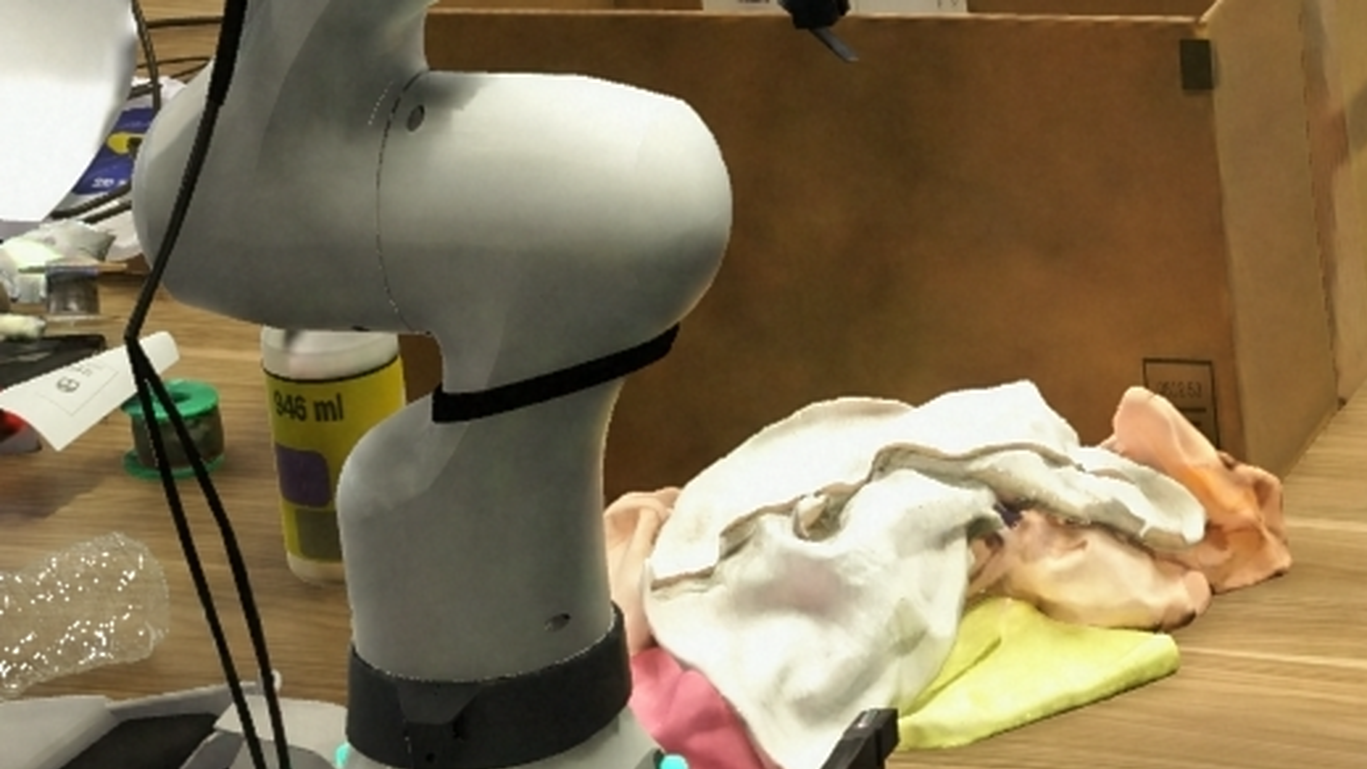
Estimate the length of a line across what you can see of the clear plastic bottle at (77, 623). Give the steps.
True span ≈ 5.9 cm
Opposite edges: (55, 553), (91, 668)
Apparent span = √((91 − 55)² + (668 − 553)²) = 121 px
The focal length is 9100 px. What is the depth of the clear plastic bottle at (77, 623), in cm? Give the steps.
Depth = focal length × true span ÷ apparent span = 9100 × 5.9 ÷ 121 = 443.7 cm
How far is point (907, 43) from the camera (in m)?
4.466
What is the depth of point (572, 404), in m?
3.768
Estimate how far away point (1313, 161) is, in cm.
459.4
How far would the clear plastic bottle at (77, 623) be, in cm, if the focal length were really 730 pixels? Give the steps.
Depth = focal length × true span ÷ apparent span = 730 × 5.9 ÷ 121 = 35.6 cm
